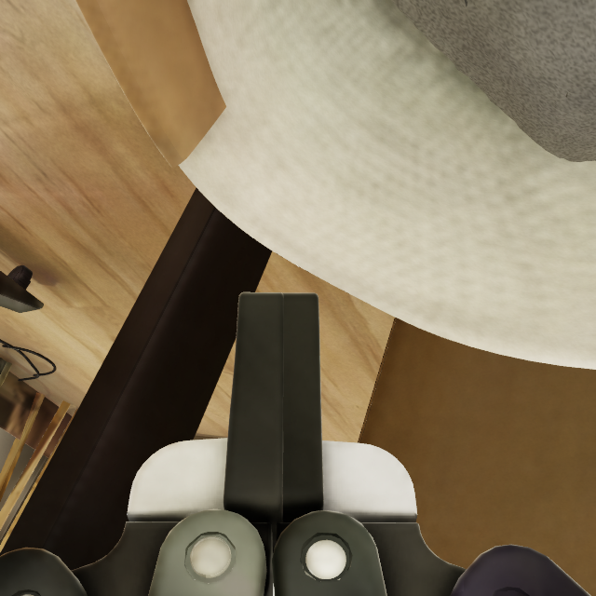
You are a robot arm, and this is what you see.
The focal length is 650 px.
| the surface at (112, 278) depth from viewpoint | 47.0 in |
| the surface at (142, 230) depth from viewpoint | 40.6 in |
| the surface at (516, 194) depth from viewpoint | 14.5 in |
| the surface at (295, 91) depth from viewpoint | 13.1 in |
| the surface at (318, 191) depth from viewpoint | 12.9 in |
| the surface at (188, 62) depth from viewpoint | 10.5 in |
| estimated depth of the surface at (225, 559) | 2.8 in |
